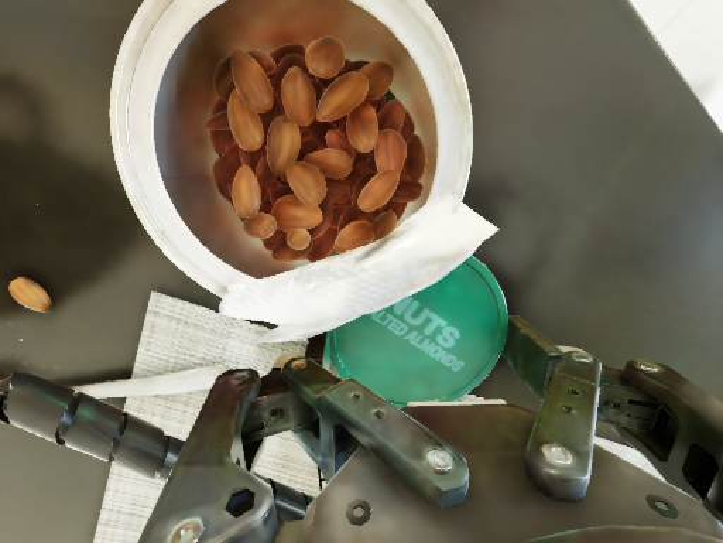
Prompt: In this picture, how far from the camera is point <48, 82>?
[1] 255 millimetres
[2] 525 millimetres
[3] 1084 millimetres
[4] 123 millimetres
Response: 4

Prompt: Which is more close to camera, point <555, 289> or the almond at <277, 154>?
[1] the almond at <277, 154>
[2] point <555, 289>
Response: 1

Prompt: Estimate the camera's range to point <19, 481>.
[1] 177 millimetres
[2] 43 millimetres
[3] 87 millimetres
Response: 1

